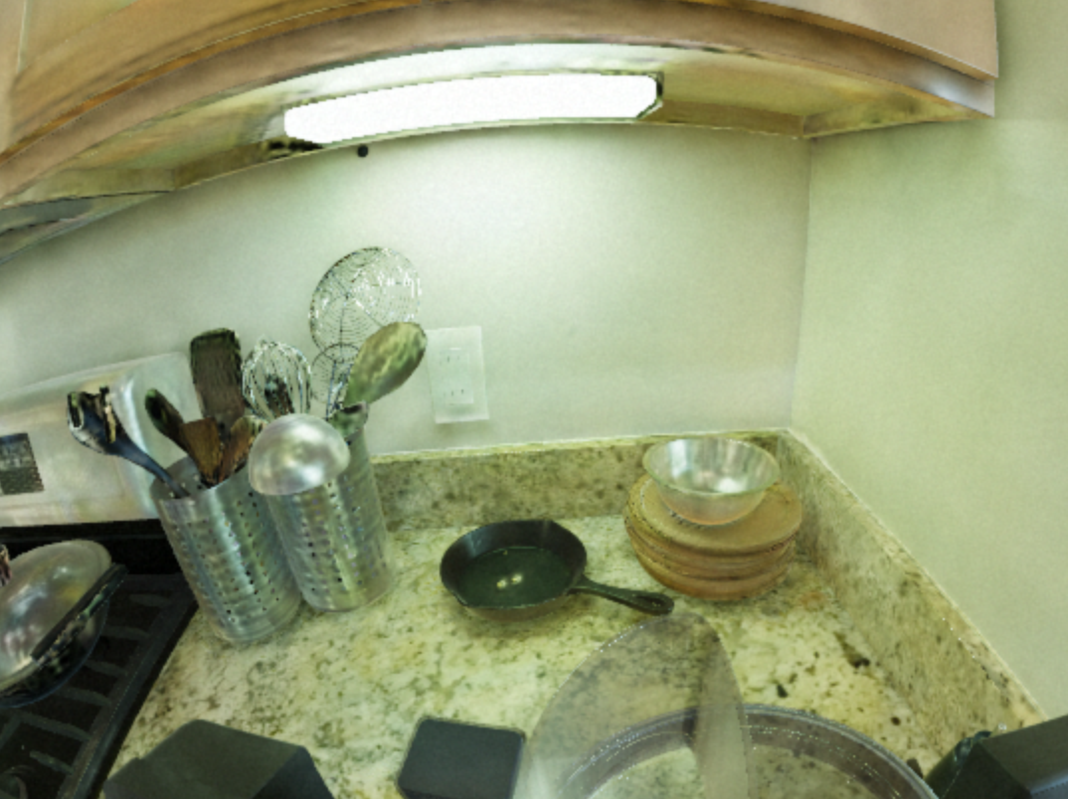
(1) What is the depth value of the serving spoon @ <396, 344>? Reply in plain English.
Solution: Approximately 44.1 centimeters.
(2) Can you estimate how wide the bowl @ <726, 478> actually is? Reply in plain English.
Solution: Around 12.2 centimeters across.
(3) Which one is more in the foreground, the small black skillet @ <522, 559> or the steel utensil holder @ <345, 583>? Reply in plain English.
Solution: Closer: the steel utensil holder
